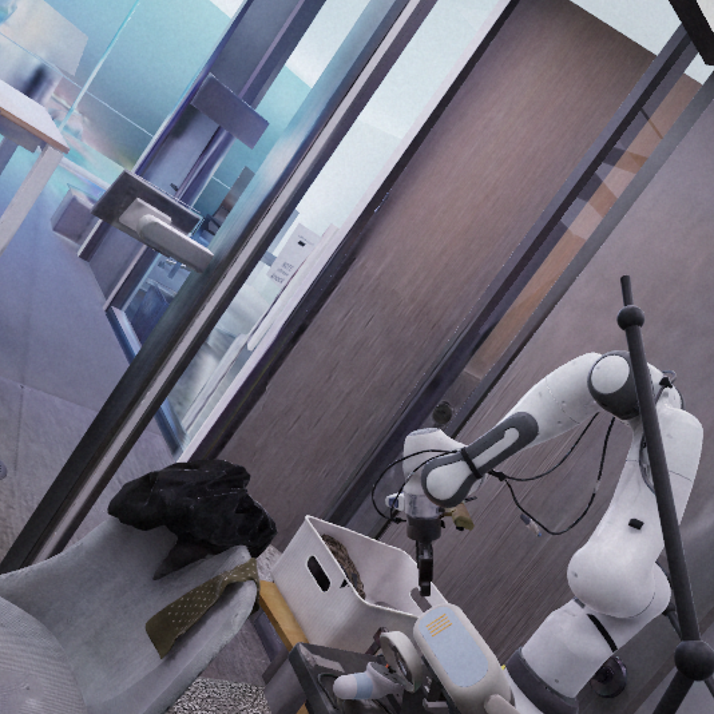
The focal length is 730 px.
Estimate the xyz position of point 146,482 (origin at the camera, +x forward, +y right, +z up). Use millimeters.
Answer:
(1412, -405, -242)

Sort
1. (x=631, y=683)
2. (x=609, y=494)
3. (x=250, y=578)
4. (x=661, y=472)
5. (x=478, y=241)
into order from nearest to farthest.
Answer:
(x=661, y=472) < (x=250, y=578) < (x=631, y=683) < (x=609, y=494) < (x=478, y=241)

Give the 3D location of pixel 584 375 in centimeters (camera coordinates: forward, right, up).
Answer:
(130.4, 41.5, -3.3)

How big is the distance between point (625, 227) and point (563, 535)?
36.57 inches

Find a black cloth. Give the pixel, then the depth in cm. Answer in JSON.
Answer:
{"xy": [217, 524], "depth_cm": 132.0}

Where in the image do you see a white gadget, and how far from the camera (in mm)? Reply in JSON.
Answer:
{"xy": [487, 686], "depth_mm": 935}

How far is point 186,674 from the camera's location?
113.4cm

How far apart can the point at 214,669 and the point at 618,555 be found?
1718mm

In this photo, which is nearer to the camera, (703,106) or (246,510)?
(246,510)

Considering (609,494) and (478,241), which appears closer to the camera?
(609,494)

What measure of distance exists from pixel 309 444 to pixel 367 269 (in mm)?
850

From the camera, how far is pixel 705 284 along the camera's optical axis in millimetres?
1837

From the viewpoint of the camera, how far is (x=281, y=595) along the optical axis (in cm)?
159.1

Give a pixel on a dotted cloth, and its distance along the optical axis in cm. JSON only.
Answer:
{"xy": [186, 607], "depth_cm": 130.7}

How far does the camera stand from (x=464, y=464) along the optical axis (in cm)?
136.1

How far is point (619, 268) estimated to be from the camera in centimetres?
207.3

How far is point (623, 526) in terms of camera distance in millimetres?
1113

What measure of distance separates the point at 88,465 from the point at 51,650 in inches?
19.85

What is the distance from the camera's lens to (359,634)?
57.64 inches

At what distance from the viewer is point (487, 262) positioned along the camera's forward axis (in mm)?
3202

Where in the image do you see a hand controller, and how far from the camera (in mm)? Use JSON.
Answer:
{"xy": [376, 673], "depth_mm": 1042}
